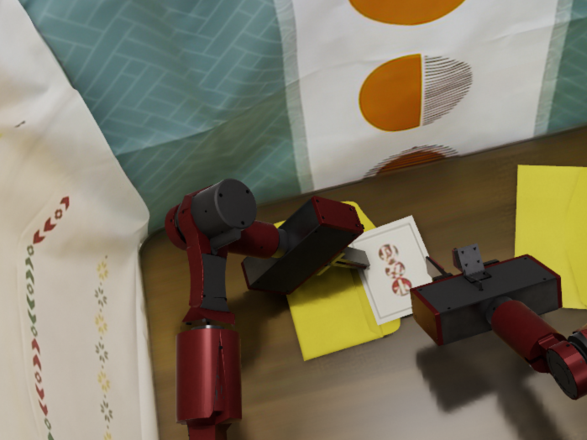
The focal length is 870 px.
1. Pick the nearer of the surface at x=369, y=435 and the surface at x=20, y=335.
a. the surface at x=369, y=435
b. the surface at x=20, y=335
b
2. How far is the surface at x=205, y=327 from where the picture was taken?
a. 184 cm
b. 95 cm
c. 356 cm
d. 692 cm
b
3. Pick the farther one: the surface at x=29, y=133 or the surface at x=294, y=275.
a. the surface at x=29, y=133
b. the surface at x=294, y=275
b
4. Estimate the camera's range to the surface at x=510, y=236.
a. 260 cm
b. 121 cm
b
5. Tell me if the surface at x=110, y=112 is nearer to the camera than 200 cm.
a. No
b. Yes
b
